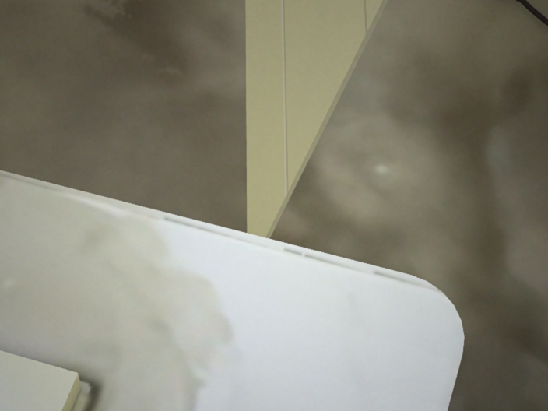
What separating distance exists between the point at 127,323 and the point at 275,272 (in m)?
0.06

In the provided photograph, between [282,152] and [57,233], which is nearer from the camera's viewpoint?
[57,233]

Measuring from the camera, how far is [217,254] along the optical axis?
2.075 ft

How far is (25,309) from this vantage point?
620mm

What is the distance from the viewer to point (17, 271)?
62.8 cm

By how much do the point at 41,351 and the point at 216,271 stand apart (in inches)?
2.78

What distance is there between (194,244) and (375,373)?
0.09m

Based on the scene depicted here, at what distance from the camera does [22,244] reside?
0.63 meters

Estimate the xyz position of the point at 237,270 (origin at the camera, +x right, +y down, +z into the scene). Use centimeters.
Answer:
(-1.3, 2.4, 62.9)

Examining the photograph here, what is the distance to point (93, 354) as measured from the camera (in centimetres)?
61.1

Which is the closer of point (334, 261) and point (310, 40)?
point (334, 261)

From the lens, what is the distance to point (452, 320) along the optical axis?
620 mm

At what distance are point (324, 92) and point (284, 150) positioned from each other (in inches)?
2.99

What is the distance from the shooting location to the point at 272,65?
1011 mm

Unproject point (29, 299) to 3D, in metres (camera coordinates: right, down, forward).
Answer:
(-0.090, 0.034, 0.622)

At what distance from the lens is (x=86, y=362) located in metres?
0.61

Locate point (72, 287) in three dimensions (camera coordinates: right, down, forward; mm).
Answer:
(-74, 30, 625)

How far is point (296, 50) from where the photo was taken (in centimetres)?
96.2

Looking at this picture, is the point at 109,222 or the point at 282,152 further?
the point at 282,152

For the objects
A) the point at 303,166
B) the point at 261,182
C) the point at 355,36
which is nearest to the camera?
the point at 355,36

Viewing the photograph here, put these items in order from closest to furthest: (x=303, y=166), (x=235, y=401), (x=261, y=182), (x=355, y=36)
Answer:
1. (x=235, y=401)
2. (x=355, y=36)
3. (x=303, y=166)
4. (x=261, y=182)

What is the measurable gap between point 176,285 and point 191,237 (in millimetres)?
21
